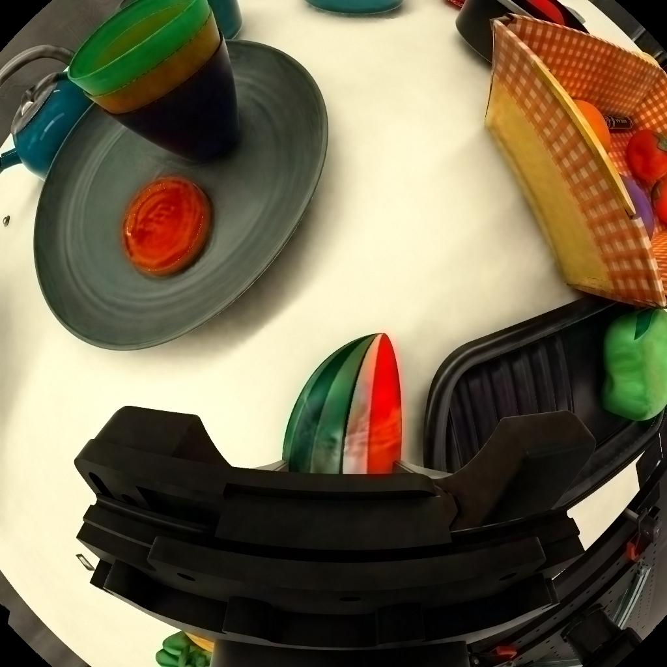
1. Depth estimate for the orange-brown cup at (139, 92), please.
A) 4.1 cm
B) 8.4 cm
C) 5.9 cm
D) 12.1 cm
B)
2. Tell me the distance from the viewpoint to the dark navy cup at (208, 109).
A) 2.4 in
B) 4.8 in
B)
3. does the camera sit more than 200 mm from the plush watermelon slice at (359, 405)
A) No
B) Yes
A)
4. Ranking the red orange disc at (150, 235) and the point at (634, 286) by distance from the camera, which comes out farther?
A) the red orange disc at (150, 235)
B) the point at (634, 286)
A)
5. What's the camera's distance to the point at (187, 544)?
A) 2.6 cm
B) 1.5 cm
A)
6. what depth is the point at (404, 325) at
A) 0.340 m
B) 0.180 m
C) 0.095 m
B)
